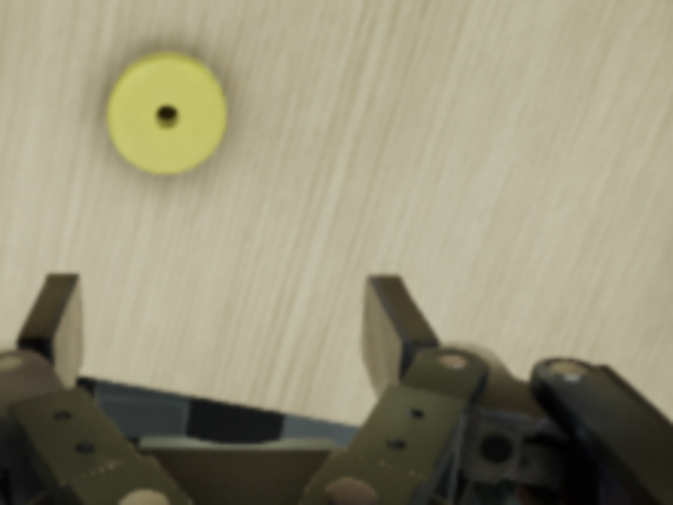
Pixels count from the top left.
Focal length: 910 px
the yellow ring at x=199, y=107 depth estimate (centimeters): 27
depth at the point at x=108, y=95 (centimeters): 28
range to the point at x=604, y=311 (centimeters): 34
dist the yellow ring at x=199, y=107 to the point at x=196, y=269 (centimeters): 6
farther from camera (the point at x=65, y=296 vs the point at x=430, y=92): point at x=430, y=92
the point at x=336, y=387–the point at x=586, y=83 distance (centimeters): 13
the point at x=196, y=269 depth from viewpoint (centimeters): 31
